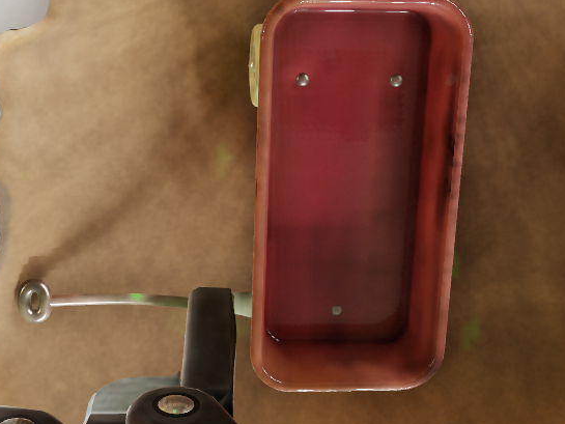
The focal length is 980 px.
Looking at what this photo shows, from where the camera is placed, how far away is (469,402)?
0.290 m

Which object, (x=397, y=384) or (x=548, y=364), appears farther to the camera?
(x=548, y=364)

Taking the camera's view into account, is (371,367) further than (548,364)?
No

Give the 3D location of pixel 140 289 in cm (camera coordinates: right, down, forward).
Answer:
(-4.0, 2.2, 27.7)

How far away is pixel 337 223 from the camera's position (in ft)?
0.854

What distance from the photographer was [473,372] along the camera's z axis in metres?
0.290

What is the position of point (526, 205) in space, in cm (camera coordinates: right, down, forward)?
(6.9, -0.2, 27.9)

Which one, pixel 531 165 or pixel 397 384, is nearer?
pixel 397 384

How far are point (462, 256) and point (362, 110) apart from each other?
0.200ft

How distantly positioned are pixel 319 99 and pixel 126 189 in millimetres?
59

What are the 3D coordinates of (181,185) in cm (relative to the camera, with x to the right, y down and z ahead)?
(-2.8, -0.8, 27.3)

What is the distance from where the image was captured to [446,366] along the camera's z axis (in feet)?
0.957

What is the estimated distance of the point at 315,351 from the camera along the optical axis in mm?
266

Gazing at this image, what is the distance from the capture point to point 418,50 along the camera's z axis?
0.249 metres

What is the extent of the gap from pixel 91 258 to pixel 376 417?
0.098 metres

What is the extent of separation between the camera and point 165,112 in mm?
264

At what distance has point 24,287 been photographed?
0.255 metres

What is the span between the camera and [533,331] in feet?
0.933

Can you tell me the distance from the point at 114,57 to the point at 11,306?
2.83 inches

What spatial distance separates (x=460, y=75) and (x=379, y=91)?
0.99 inches

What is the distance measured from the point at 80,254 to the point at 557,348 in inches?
5.41
